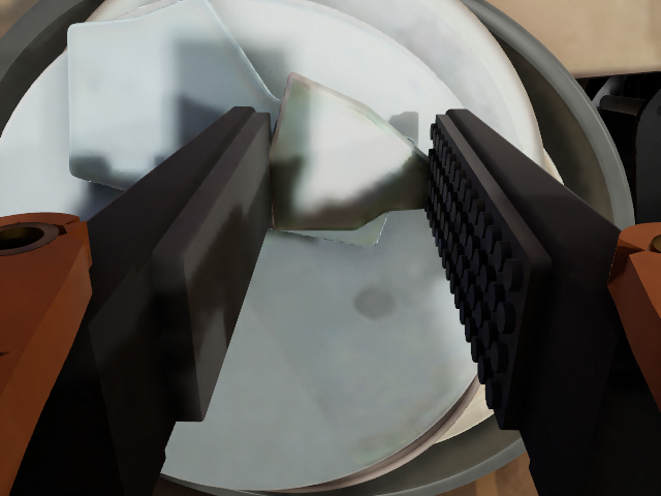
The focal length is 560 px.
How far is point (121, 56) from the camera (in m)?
0.127
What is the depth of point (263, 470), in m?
0.177
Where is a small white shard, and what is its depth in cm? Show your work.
Location: (341, 167)
Opposite edges: (269, 151), (422, 151)
Span in the image = 422 - 269 = 153 px
Physical span ≈ 2.9 cm
Distance from the camera = focal length × physical span / span in the image = 560 × 2.9 / 153 = 10.6 cm
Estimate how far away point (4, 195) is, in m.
0.149
